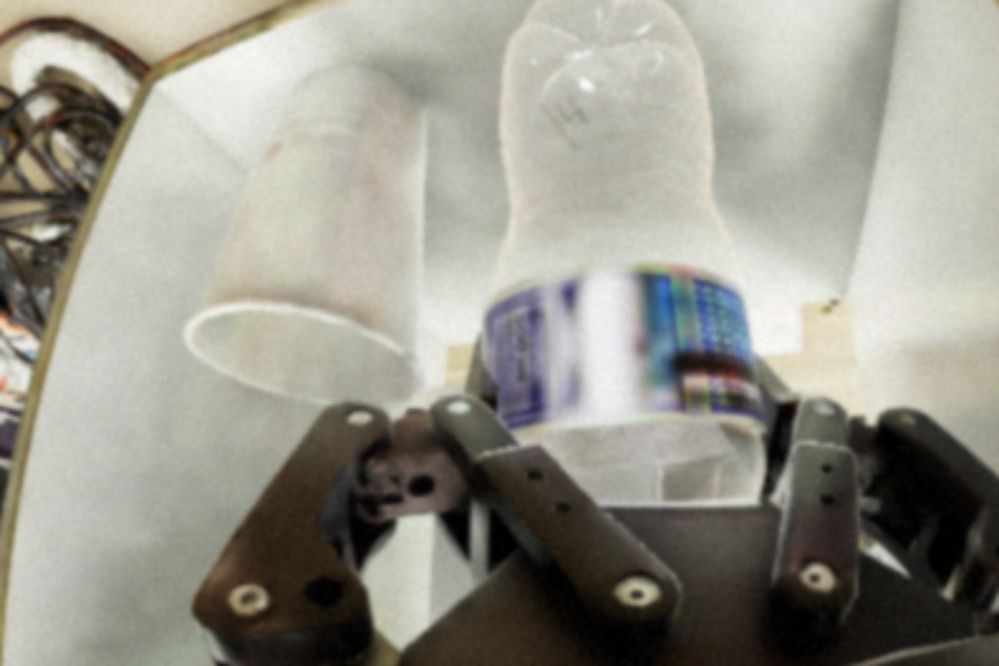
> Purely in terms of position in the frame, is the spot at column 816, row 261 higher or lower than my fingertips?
Higher.
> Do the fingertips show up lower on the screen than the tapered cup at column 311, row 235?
Yes.
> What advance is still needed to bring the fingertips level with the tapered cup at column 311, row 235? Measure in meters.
0.023 metres.
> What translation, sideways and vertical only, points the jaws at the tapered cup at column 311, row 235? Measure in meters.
Left: 0.085 metres, up: 0.030 metres.
